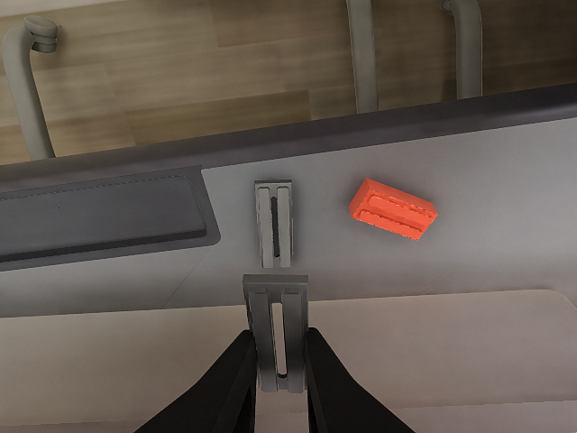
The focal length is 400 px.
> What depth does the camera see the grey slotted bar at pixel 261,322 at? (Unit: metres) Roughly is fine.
0.10m.
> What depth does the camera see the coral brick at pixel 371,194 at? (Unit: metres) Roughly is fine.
0.16m.
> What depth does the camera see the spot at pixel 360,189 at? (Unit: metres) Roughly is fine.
0.17m.
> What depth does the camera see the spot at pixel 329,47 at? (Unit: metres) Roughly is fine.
0.73m.
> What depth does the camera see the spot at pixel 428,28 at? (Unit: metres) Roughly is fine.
0.71m.
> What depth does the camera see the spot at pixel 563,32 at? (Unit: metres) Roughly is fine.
0.72m.
